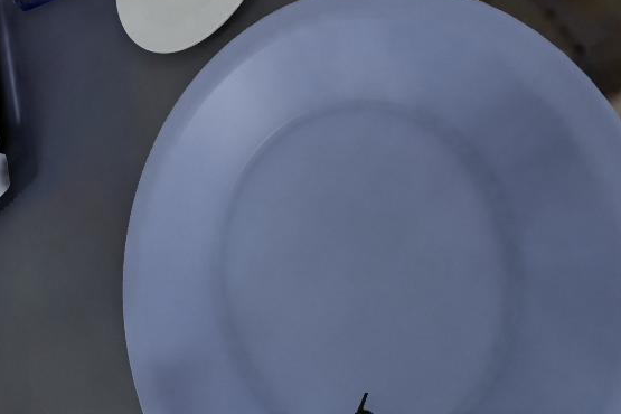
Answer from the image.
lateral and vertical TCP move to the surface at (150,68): 5.8 inches to the left, 1.6 inches up
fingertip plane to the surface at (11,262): 9.8 inches
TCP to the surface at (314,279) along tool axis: 4.6 inches
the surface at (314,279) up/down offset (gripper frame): 1.8 inches down
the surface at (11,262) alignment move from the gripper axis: 11.6 inches to the left, 4.9 inches down
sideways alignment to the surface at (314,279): 0.6 inches to the left
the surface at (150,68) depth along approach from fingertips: 10.1 inches
